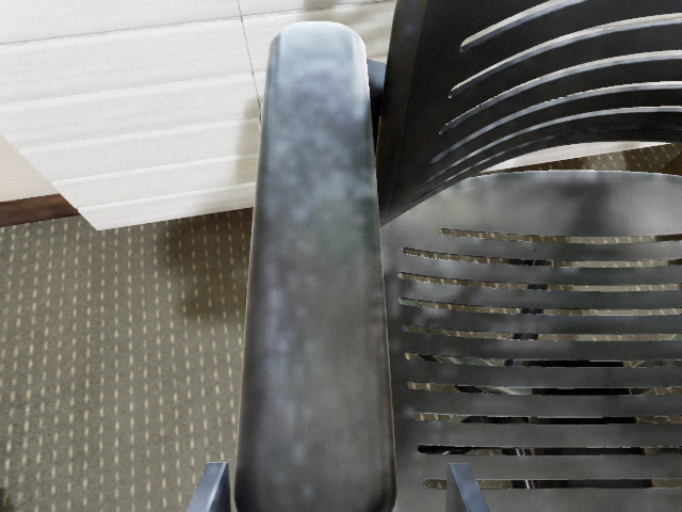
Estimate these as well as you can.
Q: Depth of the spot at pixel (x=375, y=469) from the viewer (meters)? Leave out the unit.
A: 0.157
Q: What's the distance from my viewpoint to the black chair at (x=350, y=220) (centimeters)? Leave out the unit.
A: 19.2
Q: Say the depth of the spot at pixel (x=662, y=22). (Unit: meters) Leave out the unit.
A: 0.288
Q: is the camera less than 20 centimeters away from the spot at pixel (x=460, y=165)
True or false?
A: false
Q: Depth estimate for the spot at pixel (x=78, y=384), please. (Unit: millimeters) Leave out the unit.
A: 851
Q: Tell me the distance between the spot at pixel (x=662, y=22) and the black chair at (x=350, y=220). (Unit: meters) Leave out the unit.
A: 0.248
